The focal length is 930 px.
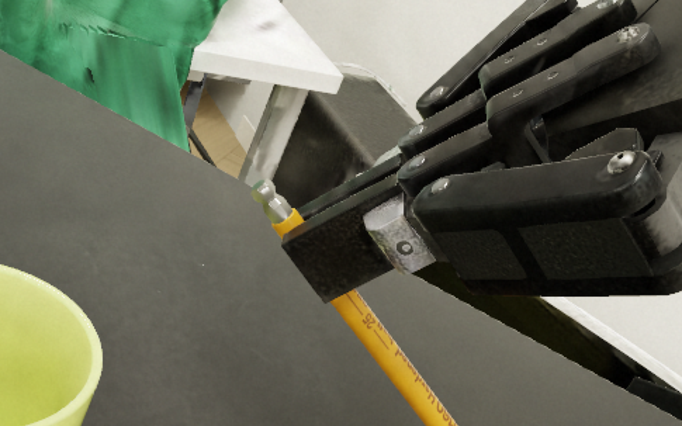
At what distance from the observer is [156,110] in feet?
2.722

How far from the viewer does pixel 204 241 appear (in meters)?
0.587

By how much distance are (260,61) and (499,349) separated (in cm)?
45.1

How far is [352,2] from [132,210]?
1569 mm

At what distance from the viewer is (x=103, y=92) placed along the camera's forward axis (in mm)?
820

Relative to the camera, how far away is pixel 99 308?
0.495 meters

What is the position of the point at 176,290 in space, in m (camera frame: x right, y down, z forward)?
(-0.094, 0.044, 0.534)

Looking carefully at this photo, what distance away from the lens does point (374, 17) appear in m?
1.999

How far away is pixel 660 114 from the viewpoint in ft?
0.611

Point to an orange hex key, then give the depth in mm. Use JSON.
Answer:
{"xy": [412, 394], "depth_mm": 269}

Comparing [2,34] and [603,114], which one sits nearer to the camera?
[603,114]

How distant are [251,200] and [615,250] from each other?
1.609ft

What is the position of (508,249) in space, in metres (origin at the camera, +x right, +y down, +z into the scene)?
(0.035, 0.008, 0.193)

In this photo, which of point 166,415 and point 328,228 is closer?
point 328,228

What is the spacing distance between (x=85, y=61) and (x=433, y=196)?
2.230 feet

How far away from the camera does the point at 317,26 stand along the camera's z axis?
86.11 inches

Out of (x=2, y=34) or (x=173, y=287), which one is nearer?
(x=173, y=287)

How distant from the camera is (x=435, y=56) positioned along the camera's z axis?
5.982ft
